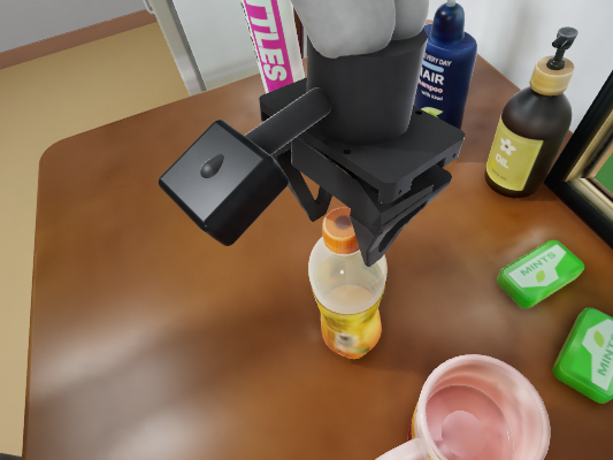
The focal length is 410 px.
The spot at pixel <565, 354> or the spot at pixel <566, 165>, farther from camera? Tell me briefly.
The spot at pixel <566, 165>, by depth.
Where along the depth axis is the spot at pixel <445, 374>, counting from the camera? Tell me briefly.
13.8 inches.
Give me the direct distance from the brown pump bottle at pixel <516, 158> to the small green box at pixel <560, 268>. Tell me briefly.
It's about 5.4 inches.
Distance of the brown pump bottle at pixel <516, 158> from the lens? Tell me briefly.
It's about 18.8 inches away.
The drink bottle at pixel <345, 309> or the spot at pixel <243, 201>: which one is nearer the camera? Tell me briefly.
That would be the spot at pixel <243, 201>.
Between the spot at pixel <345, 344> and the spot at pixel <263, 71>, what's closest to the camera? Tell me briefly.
It looks like the spot at pixel <345, 344> is nearer.
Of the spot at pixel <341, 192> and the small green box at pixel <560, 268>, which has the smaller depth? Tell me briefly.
The spot at pixel <341, 192> is in front.
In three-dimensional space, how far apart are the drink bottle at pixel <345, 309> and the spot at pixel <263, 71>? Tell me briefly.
Around 17.5 inches, point to point.
